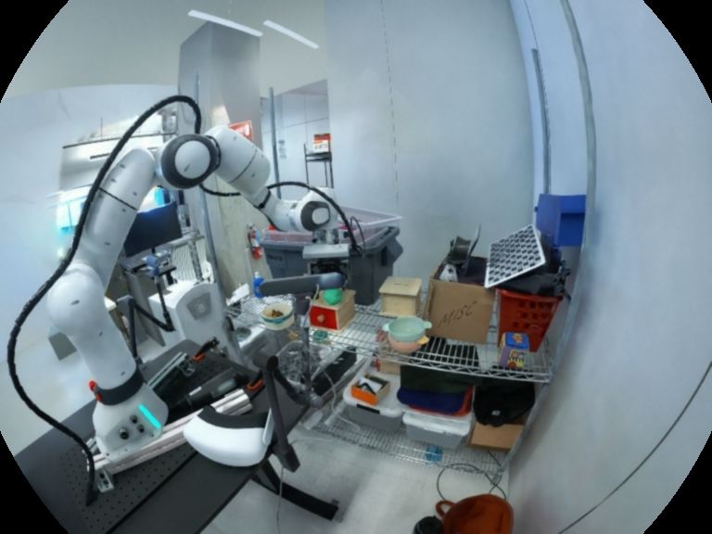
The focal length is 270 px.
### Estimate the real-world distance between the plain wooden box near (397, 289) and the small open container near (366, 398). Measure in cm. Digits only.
51.4

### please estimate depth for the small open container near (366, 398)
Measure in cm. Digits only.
109.9

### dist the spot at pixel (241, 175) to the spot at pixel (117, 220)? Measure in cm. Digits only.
28.1

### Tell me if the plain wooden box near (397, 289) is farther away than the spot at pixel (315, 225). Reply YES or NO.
YES.

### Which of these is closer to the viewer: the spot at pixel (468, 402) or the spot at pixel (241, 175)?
spot at pixel (241, 175)

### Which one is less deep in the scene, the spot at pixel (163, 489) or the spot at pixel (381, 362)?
spot at pixel (163, 489)

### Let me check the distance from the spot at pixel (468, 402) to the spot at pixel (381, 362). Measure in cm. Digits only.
46.8

